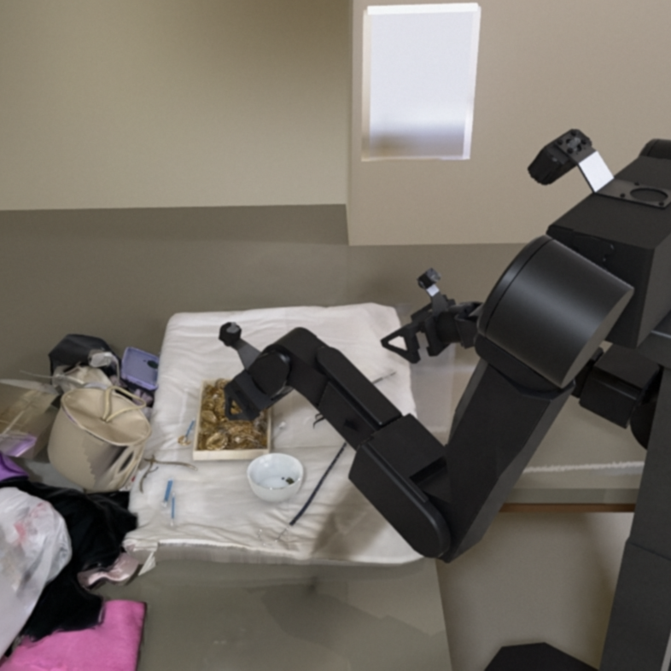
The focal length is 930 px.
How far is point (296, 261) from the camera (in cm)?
220.6
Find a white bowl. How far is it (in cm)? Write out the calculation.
Pixel: (281, 466)
Endpoints: (248, 477), (301, 477)
Size in the image = 301 - 248 = 53 px
True size: about 8.5 cm
Depth = focal length * true size / size in the image = 930 * 8.5 / 53 = 149.2 cm
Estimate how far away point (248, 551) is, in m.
1.33
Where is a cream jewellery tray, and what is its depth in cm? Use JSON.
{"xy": [230, 456], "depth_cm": 151.1}
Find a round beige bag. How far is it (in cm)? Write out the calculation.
Pixel: (111, 450)
Endpoints: (55, 418), (142, 454)
Size in the image = sqrt((142 - 55)^2 + (454 - 418)^2) = 94 px
True size: about 14.4 cm
Depth = focal length * true size / size in the image = 930 * 14.4 / 94 = 142.5 cm
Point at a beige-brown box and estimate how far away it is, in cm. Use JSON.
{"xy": [2, 417], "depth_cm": 146.7}
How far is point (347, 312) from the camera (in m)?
1.91
